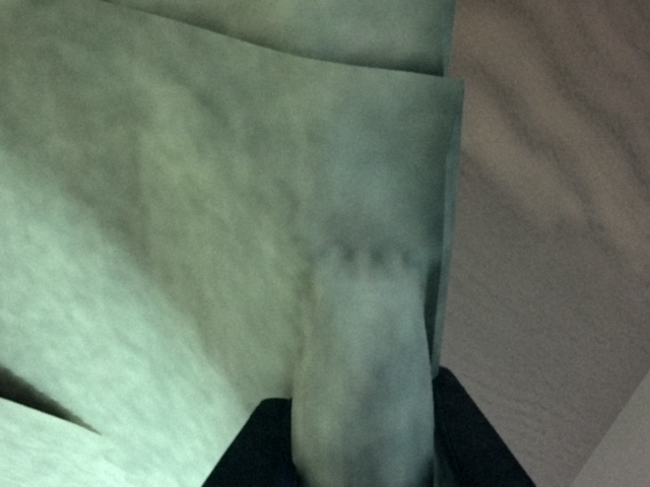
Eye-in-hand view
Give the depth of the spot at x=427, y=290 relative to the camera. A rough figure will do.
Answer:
8 cm
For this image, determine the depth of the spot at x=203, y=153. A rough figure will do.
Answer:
9 cm
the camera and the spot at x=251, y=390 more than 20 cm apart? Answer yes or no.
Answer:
No
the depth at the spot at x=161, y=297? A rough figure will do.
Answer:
11 cm
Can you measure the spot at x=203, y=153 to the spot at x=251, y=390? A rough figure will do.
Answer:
3 cm
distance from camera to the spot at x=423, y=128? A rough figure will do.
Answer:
8 cm
